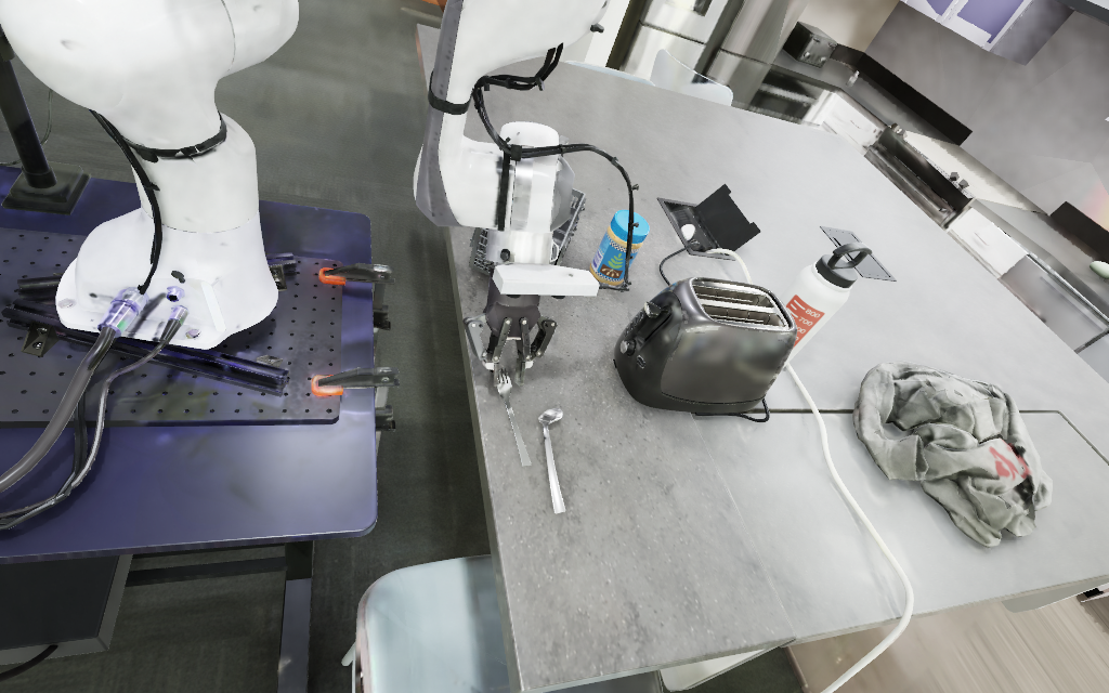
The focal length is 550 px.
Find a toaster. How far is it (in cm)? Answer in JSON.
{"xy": [733, 323], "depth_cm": 82.2}
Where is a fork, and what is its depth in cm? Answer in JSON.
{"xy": [520, 444], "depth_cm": 76.6}
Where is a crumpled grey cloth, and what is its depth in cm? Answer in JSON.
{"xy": [953, 428], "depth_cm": 102.3}
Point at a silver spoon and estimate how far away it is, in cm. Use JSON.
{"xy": [557, 496], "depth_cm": 72.2}
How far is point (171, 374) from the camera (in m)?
0.66
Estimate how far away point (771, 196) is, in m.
1.66
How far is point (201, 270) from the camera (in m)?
0.60
